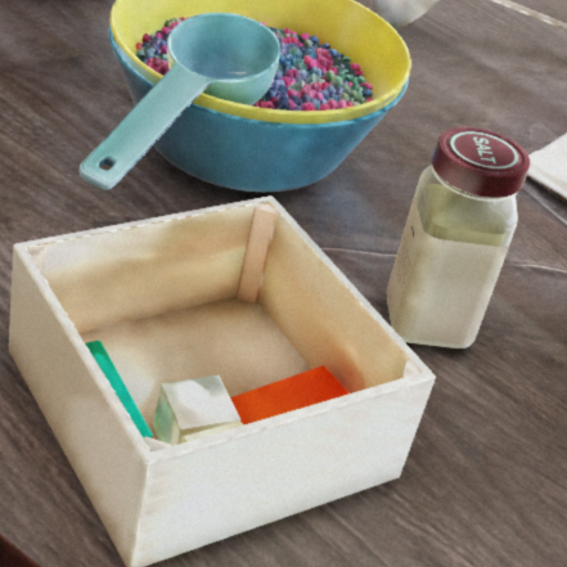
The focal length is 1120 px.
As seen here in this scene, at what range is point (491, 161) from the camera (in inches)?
20.18

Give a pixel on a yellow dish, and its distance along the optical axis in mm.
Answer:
(378, 44), 682 mm

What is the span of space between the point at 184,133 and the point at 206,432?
210mm

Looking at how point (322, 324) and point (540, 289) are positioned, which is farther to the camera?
point (540, 289)

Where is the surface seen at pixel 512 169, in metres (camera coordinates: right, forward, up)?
(0.104, 0.512, 0.052)

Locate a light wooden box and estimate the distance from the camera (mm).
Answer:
(270, 301), 551 mm

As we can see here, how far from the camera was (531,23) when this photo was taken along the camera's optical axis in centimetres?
91.2

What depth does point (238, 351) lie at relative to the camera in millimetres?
531

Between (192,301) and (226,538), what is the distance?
5.35 inches

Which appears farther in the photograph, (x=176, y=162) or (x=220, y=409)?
(x=176, y=162)

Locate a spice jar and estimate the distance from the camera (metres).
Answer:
(421,302), 0.548 metres

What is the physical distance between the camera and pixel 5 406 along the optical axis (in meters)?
0.48

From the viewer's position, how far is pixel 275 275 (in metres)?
0.54

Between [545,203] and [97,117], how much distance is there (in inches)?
11.06

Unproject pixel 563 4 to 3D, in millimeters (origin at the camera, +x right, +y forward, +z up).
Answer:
(237, 956, 237)

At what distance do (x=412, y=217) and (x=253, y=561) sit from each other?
192mm

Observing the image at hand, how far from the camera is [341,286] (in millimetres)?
494

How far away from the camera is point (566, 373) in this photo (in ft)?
1.88

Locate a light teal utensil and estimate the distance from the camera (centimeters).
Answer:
[197,66], 62.0 centimeters

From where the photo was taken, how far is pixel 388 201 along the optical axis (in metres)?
0.67

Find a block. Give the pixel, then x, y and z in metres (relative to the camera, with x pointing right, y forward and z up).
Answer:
(180, 405), at (-0.042, 0.460, -0.050)

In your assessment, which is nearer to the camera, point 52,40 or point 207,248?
point 207,248
